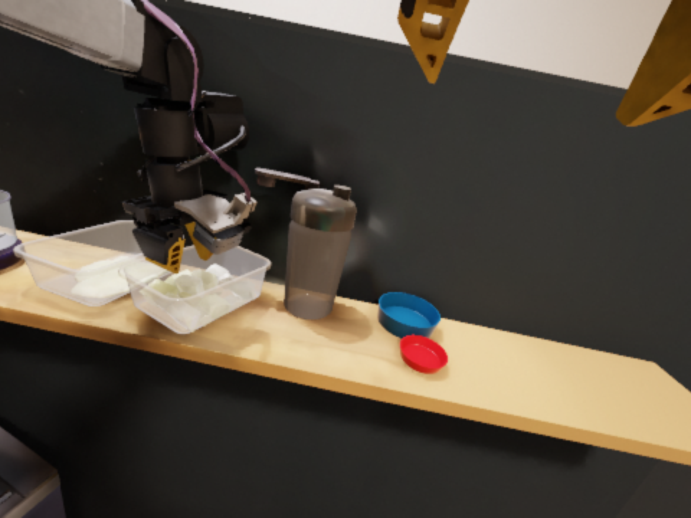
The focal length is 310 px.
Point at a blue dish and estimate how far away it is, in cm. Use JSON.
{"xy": [400, 324], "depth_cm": 45.4}
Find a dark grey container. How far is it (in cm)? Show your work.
Pixel: (304, 281)
Edges: (302, 177), (332, 310)
Apparent size = sqrt((332 - 302)^2 + (310 - 177)^2) = 136 px
Physical size ≈ 20.3 cm
Distance = focal length * physical size / apparent size = 310 * 20.3 / 136 = 46.3 cm
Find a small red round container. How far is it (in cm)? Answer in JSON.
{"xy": [419, 356], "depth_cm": 43.4}
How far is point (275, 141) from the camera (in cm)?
47.7
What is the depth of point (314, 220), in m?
0.394
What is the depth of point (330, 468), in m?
0.706
